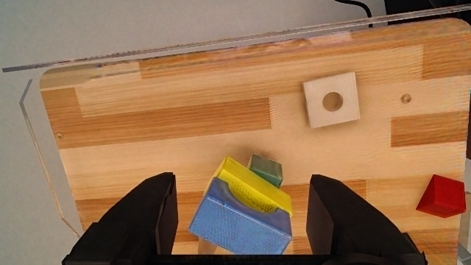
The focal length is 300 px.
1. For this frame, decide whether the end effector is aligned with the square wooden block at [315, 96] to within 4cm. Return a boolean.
False
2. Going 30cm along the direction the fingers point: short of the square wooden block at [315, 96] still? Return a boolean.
False
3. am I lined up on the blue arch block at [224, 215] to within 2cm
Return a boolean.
False
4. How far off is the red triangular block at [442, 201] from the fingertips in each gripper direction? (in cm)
right by 18, down by 8, forward by 13
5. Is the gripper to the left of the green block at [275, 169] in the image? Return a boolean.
True
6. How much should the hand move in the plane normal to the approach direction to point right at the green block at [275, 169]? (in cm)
right by 3, down by 4
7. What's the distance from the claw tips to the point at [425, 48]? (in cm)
23
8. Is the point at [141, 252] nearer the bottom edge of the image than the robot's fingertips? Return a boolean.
True
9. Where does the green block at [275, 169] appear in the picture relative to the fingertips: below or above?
Above
